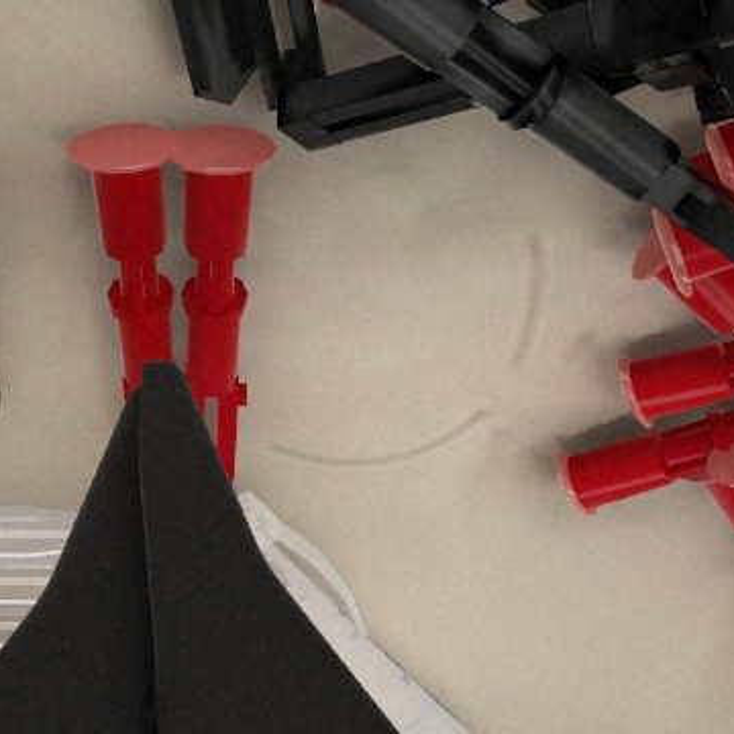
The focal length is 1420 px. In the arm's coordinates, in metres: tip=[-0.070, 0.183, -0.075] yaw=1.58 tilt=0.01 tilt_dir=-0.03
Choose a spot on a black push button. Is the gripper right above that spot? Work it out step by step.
Black push button: at (594, 131)
Where the gripper would land: (155, 246)
Gap right in the picture ≈ 0.035 m
Gap up in the picture ≈ 0.029 m
Picture right, in the arm's axes = (cos(yaw), sin(yaw)) = (cos(1.58), sin(1.58)) = (-0.009, 1.000)
Picture up, in the arm's axes = (-sin(yaw), cos(yaw)) = (-1.000, -0.009)
Move = gap right * picture right + gap up * picture up = 0.035 * (-0.009, 1.000) + 0.029 * (-1.000, -0.009) = (-0.029, 0.035) m
Goal = tip + move = (-0.070, 0.183) + (-0.029, 0.035) = (-0.099, 0.218) m
Length of the move = sqrt((-0.029)^2 + 0.035^2) = 0.045 m
Lined up (within 0.02 m)? 0.045 >= 0.02, so no
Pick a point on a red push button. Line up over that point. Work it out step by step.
Red push button: at (219, 178)
Where the gripper would land: (155, 246)
Gap right in the picture ≈ 0.006 m
Gap up in the picture ≈ 0.010 m
Picture right, in the arm's axes = (cos(yaw), sin(yaw)) = (cos(1.58), sin(1.58)) = (-0.009, 1.000)
Picture up, in the arm's axes = (-sin(yaw), cos(yaw)) = (-1.000, -0.009)
Move = gap right * picture right + gap up * picture up = 0.006 * (-0.009, 1.000) + 0.010 * (-1.000, -0.009) = (-0.010, 0.006) m
Goal = tip + move = (-0.070, 0.183) + (-0.010, 0.006) = (-0.080, 0.189) m
Length of the move = sqrt((-0.010)^2 + 0.006^2) = 0.012 m
Lined up to begin with (within 0.02 m)? 0.012 < 0.02, so yes
